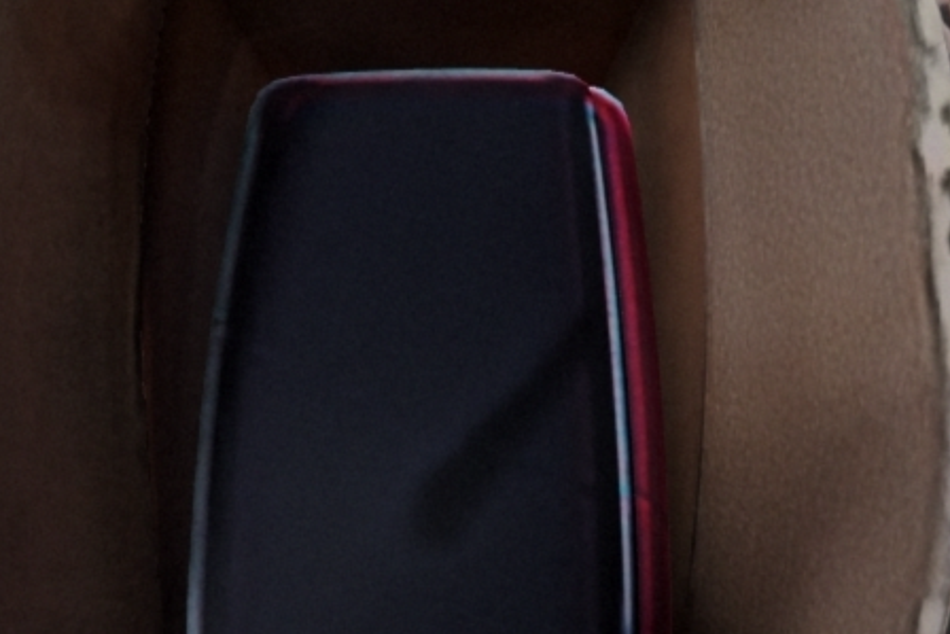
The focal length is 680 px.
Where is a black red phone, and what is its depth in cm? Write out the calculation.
Location: (365, 439)
Edges: (192, 499), (667, 499)
Apparent span = 667 − 192 = 475 px
True span ≈ 8.3 cm
Depth = focal length × true span ÷ apparent span = 680 × 8.3 ÷ 475 = 11.9 cm
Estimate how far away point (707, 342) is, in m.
0.115
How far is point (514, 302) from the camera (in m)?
0.122
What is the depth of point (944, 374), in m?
0.060
